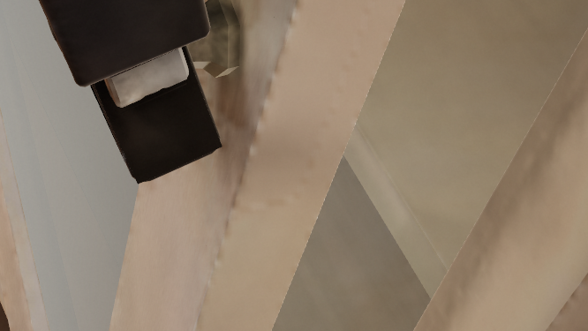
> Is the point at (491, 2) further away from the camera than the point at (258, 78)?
Yep.
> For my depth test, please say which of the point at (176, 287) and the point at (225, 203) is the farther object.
The point at (176, 287).
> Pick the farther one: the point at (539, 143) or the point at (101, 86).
The point at (539, 143).
